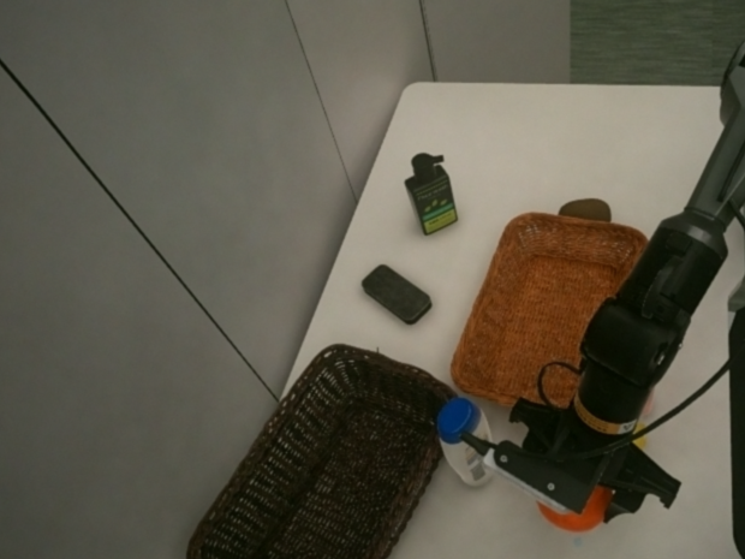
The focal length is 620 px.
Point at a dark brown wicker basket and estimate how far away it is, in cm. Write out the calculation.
Position in the image: (400, 378)
Edges: (253, 441), (404, 529)
Size in the image = √((404 − 253)² + (529 − 441)²) = 175 px
Physical size ≈ 20.3 cm
Depth = focal length × physical size / size in the image = 620 × 20.3 / 175 = 71.9 cm
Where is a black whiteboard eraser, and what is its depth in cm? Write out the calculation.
Position in the image: (413, 303)
Edges: (385, 308), (407, 280)
Size in the image = √((407 − 385)² + (308 − 280)²) = 36 px
Physical size ≈ 5.3 cm
Depth = focal length × physical size / size in the image = 620 × 5.3 / 36 = 91.3 cm
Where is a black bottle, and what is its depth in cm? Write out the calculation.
Position in the image: (431, 208)
Edges: (410, 198), (451, 186)
Size in the image = √((451 − 410)² + (198 − 186)²) = 43 px
Physical size ≈ 6.6 cm
Depth = focal length × physical size / size in the image = 620 × 6.6 / 43 = 95.2 cm
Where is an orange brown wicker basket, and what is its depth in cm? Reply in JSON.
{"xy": [597, 230], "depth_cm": 86.5}
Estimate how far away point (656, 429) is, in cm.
75.7
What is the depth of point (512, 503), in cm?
73.3
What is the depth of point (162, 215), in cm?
60.2
